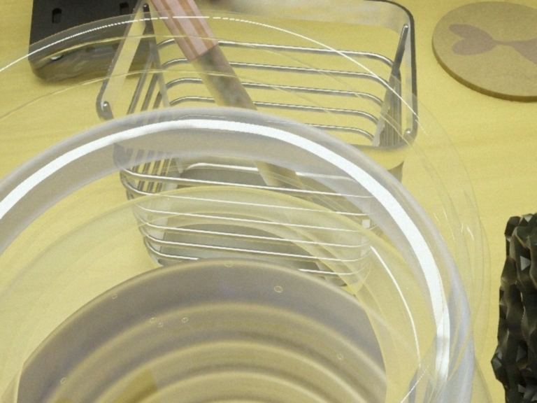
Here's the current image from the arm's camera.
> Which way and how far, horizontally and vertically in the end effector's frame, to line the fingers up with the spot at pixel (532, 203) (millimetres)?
To line the gripper up with the spot at pixel (532, 203) in its own frame, it should move 137 mm right and 120 mm down.
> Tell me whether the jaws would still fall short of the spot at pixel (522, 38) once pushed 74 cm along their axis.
No
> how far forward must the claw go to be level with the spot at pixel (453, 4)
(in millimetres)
The forward distance from the fingertips along the tool axis to the spot at pixel (453, 4) is 365 mm.
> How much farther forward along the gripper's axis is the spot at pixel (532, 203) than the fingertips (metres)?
The forward distance from the fingertips along the tool axis to the spot at pixel (532, 203) is 0.209 m.
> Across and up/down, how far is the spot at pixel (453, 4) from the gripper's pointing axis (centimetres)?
The sideways and vertical offset from the gripper's axis to the spot at pixel (453, 4) is 12.8 cm right and 6.3 cm down.
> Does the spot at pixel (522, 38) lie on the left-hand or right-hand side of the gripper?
Compared with the jaws, the spot at pixel (522, 38) is off to the right.
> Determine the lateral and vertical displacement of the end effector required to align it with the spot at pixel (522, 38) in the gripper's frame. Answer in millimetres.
The alignment correction needed for the spot at pixel (522, 38) in the gripper's frame is 161 mm right and 73 mm down.
